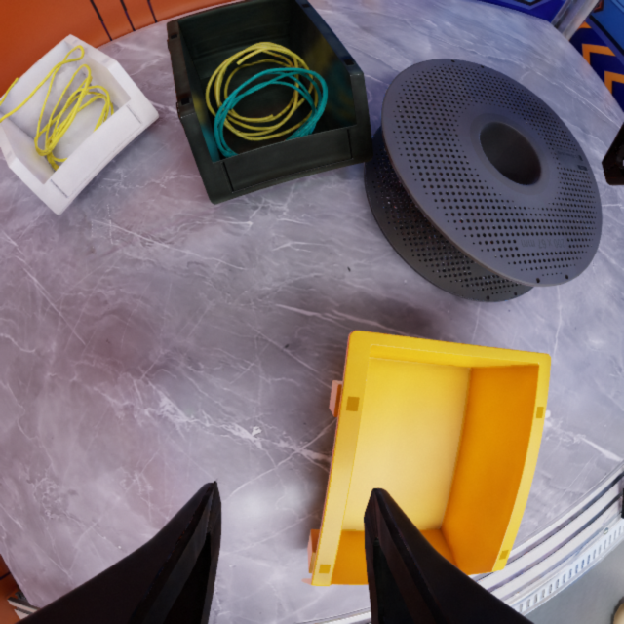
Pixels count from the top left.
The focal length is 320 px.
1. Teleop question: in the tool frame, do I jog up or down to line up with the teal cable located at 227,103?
up
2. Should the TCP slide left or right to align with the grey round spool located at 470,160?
right
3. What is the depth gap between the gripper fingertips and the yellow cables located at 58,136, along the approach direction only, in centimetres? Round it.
18 centimetres
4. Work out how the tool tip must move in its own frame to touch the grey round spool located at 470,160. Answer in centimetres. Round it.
11 centimetres right; 12 centimetres up; 13 centimetres forward
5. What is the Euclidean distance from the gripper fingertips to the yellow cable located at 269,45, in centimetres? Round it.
30 centimetres
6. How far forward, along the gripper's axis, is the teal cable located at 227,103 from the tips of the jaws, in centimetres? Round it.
20 centimetres
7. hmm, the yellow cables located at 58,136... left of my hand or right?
left
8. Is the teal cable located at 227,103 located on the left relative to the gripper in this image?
yes
